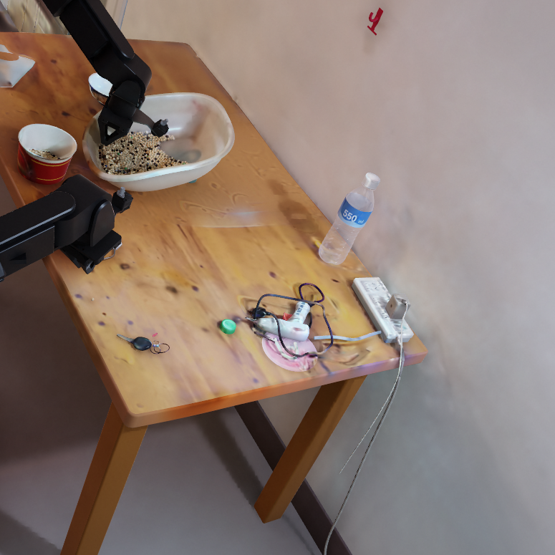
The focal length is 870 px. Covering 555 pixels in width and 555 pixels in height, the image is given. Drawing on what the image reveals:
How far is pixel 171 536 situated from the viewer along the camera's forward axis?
210.9 cm

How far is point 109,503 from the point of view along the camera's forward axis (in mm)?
1734

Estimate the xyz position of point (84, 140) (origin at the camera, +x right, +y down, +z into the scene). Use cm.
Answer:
(-41.0, -29.1, 185.2)

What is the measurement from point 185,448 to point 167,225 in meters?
0.757

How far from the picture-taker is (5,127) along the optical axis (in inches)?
73.89

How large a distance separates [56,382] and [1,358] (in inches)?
6.35

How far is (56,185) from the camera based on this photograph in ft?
5.877

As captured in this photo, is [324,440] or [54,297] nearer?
[324,440]

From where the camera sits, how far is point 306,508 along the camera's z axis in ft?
7.391

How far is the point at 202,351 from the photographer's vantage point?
1.580 m

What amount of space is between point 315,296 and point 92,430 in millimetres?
805

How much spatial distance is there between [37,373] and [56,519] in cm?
45.1

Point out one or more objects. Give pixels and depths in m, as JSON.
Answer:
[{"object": "white glue gun", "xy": [298, 331], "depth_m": 1.664}, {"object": "pink round disc", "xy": [311, 359], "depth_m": 1.660}, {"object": "white power strip", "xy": [368, 289], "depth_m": 1.845}, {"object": "clear water bottle", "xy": [352, 209], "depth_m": 1.816}, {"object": "round tapered container", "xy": [51, 157], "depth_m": 1.822}]

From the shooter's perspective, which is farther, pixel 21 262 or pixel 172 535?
pixel 172 535

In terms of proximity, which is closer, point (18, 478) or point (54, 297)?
point (18, 478)

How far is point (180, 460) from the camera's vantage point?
7.499 feet

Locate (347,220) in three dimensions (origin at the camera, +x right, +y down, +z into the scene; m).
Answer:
(0.148, -0.120, 1.833)

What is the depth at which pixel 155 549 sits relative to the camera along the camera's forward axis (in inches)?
81.35
